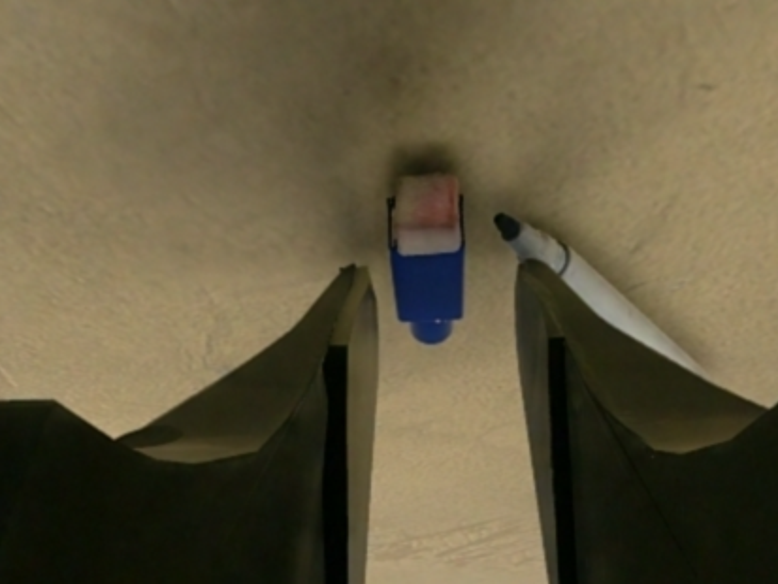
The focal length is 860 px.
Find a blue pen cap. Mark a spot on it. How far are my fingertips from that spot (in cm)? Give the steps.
Where the fingertips would meet: at (442, 255), depth ≈ 14.6 cm
Blue pen cap: at (432, 300), depth ≈ 15.0 cm
Forward = object depth − fingertip depth = 15.0 − 14.6 = 0.4 cm
Right of the fingertips ≈ -0.2 cm
Down from the fingertips ≈ 0.8 cm
Distance = √(forward² + right² + down²) = √(0.4² + (-0.2)² + 0.8²) = 0.9 cm
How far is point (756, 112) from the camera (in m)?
0.132
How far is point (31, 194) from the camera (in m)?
0.144
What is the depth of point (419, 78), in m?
0.125
